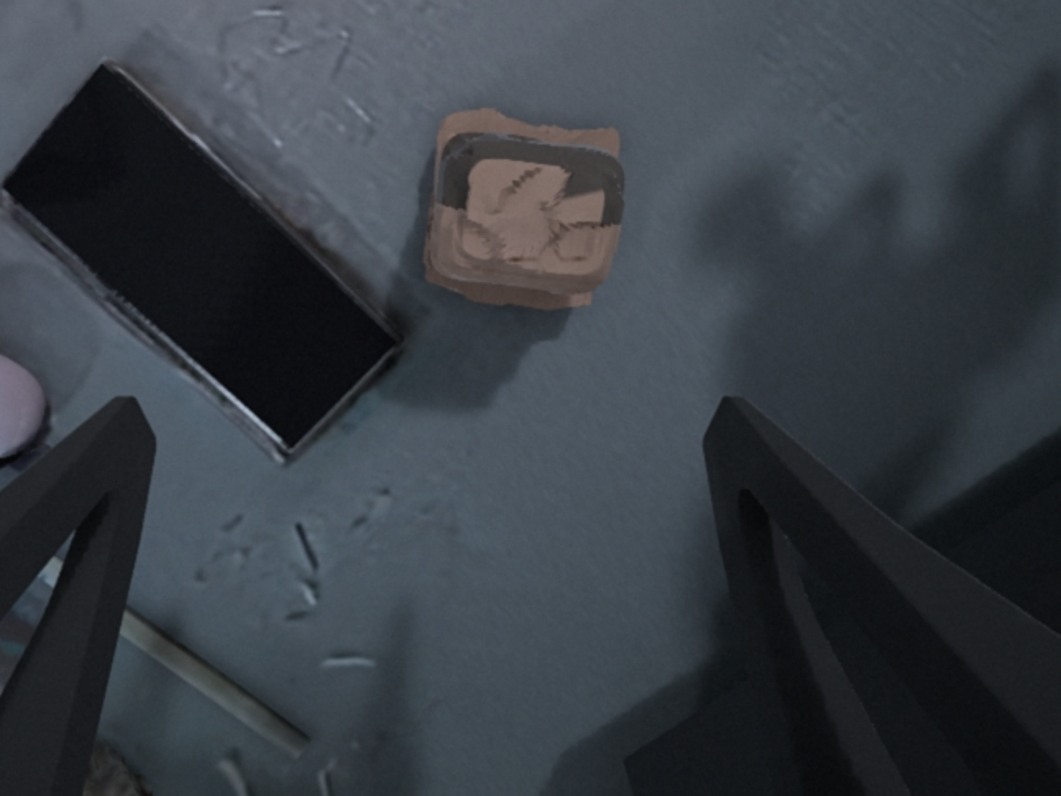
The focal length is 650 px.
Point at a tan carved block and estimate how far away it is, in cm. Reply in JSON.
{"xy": [488, 220], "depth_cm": 19.1}
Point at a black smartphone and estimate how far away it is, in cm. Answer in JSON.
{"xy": [230, 281], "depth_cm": 27.5}
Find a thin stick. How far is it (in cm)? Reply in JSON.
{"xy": [278, 724], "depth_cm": 32.1}
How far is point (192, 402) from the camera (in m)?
0.297
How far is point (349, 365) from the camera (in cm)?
28.0
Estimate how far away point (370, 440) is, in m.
0.297
